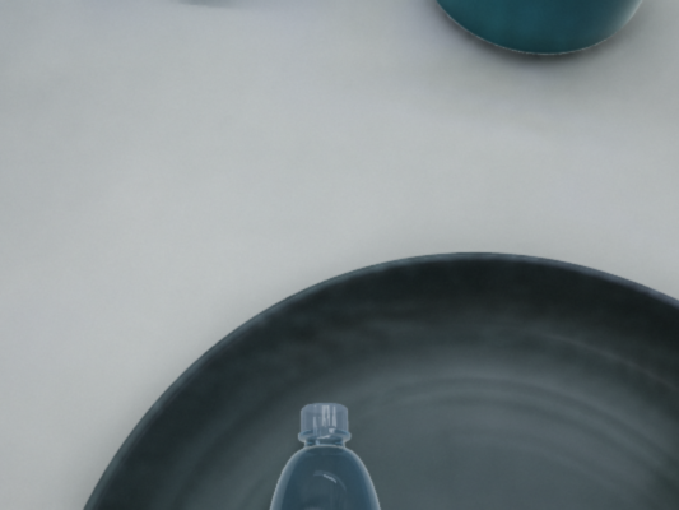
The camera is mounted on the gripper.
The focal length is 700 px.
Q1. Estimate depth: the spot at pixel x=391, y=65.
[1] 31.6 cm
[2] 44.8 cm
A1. [1]

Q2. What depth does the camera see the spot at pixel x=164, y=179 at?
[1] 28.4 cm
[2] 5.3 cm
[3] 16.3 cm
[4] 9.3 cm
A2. [1]

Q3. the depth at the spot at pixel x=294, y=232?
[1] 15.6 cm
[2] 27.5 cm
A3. [2]

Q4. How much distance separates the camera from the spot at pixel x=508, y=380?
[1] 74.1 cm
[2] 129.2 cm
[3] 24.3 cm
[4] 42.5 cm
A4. [3]

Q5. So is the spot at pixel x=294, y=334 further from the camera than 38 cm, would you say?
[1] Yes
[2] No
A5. [2]

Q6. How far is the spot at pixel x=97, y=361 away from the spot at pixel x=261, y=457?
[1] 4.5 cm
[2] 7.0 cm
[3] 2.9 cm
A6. [2]

